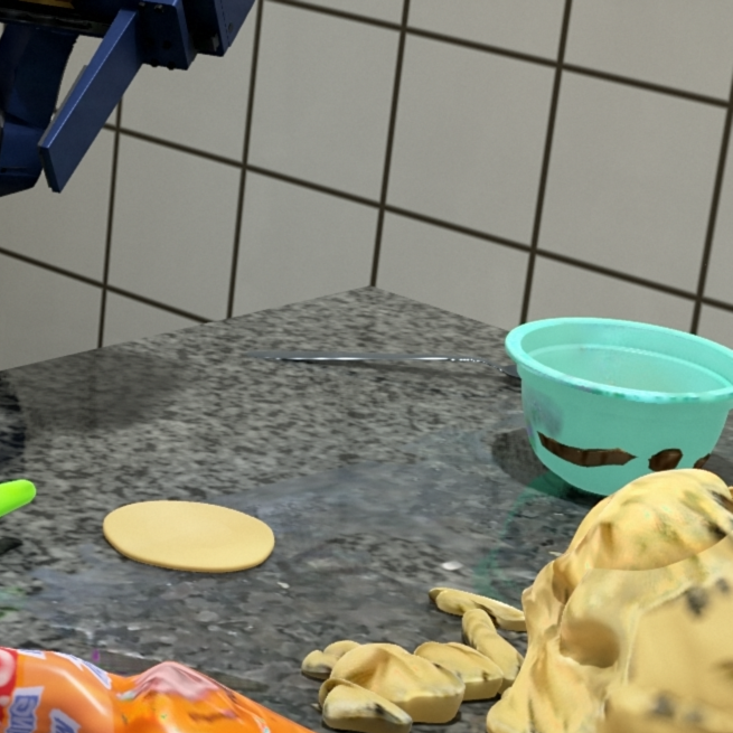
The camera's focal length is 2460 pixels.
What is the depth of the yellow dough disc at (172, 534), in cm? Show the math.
True size: about 7.4 cm
Endpoints: (103, 528), (274, 544)
Size in pixels = sqrt((274 - 103)^2 + (544 - 528)^2) = 172 px
Distance from the camera = focal length * true size / size in pixels = 2460 * 7.4 / 172 = 105.8 cm
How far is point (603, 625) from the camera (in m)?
0.89
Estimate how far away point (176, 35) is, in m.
1.06
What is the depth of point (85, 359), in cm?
129.1
